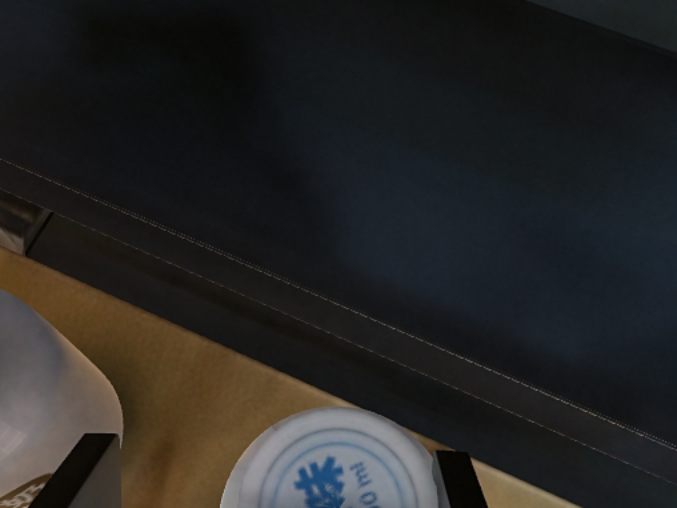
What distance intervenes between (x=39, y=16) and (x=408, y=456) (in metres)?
0.57

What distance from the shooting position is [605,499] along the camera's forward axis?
84.7 cm

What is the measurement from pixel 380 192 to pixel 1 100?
0.29 m

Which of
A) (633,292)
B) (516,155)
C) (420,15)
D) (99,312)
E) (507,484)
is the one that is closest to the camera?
(507,484)

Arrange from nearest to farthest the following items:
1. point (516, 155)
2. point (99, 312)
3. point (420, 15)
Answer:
point (99, 312) < point (516, 155) < point (420, 15)

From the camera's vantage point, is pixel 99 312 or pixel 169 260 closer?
pixel 99 312

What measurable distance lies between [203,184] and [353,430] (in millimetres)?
417

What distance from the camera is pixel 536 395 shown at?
0.50 metres

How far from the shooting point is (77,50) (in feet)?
1.93

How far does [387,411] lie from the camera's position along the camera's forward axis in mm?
879

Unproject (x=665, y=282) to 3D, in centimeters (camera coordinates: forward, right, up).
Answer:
(52.6, 22.4, -1.9)

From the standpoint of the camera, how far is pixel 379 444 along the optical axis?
148 millimetres

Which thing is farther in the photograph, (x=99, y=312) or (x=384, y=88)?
(x=384, y=88)

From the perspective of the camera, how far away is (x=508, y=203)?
0.55 metres

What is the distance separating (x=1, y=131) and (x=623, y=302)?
1.516 feet

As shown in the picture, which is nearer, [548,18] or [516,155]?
[516,155]

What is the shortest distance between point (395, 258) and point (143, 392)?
10.97 inches

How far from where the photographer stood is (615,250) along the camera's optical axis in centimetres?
53.4

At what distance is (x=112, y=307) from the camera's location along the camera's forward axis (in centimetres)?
28.9

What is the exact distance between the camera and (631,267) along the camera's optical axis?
1.736 ft

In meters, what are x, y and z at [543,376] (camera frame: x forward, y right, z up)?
(0.497, 0.134, -0.080)

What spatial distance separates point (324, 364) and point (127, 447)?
637mm

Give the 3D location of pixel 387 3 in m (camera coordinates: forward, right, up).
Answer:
(0.614, 0.039, 0.201)
